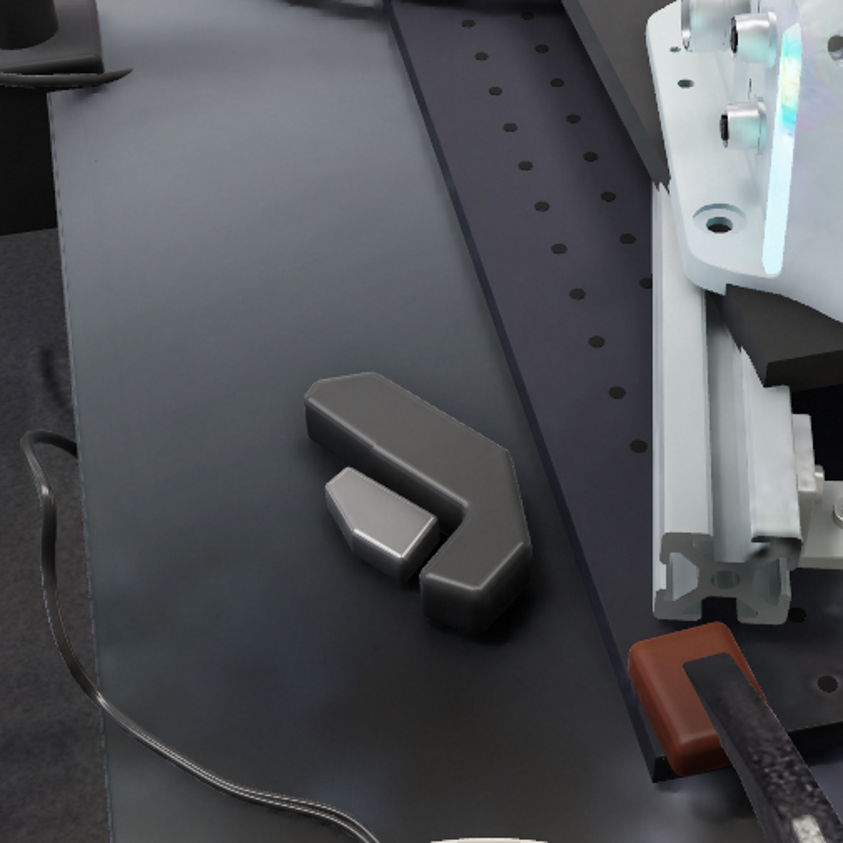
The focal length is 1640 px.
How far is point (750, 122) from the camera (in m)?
0.501
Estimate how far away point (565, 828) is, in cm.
44.7
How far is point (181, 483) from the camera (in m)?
0.532
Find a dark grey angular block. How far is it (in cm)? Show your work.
Position in the image: (459, 468)
Opposite edges: (357, 556), (470, 427)
Apparent size = √((470 - 357)² + (556 - 427)²) = 171 px
Actual size ≈ 5.5 cm
Depth = focal length · actual size / apparent size = 1640 · 5.5 / 171 = 52.7 cm
